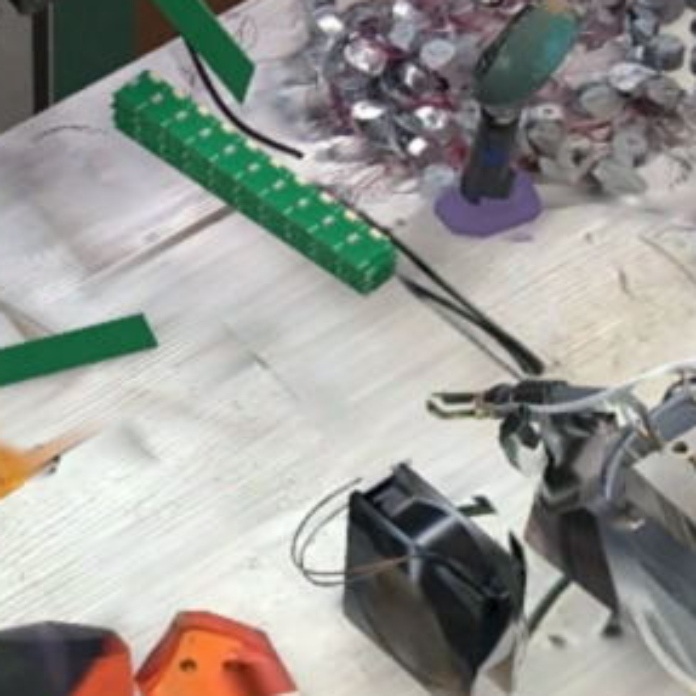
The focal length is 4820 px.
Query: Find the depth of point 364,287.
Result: 3.06 metres
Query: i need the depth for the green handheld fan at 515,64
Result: 2.99 metres
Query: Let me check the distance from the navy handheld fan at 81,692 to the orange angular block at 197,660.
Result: 0.09 metres
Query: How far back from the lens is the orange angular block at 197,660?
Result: 2.84 metres
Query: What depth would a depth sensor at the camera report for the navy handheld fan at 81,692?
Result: 2.78 metres
